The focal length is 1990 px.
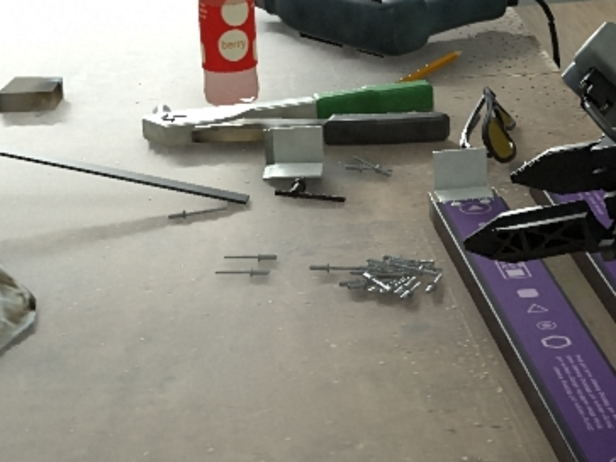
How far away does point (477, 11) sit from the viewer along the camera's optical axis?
2.053 meters

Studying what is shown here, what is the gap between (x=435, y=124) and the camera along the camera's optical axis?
1740mm

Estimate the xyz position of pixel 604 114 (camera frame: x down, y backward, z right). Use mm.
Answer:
(-61, -1049, 156)

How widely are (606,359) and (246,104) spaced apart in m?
0.626

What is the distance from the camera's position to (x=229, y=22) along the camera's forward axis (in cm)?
183.6

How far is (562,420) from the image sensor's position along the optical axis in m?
1.188

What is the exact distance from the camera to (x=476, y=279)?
4.589ft

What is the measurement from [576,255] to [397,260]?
0.130 metres

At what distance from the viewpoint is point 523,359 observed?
127.1cm

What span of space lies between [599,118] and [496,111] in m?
0.723

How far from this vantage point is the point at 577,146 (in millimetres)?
1166

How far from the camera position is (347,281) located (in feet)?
4.746

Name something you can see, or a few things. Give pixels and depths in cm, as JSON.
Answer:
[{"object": "red drink bottle", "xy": [218, 29], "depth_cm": 183.9}, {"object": "rivet gun", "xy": [364, 124], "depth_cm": 174.1}, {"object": "black glasses", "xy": [498, 140], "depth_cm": 169.9}, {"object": "electric drill", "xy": [326, 19], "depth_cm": 204.7}]

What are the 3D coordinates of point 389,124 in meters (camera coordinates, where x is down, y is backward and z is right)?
(-0.093, -1.740, 0.071)
